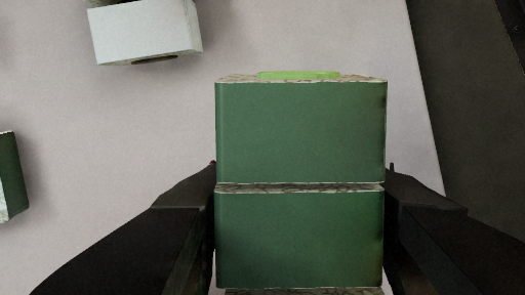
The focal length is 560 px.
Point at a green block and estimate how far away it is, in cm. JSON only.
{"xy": [347, 138], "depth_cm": 11.3}
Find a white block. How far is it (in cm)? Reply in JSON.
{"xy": [120, 39], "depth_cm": 20.4}
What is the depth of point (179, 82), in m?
0.243
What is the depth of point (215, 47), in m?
0.241
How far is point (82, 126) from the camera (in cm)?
24.5
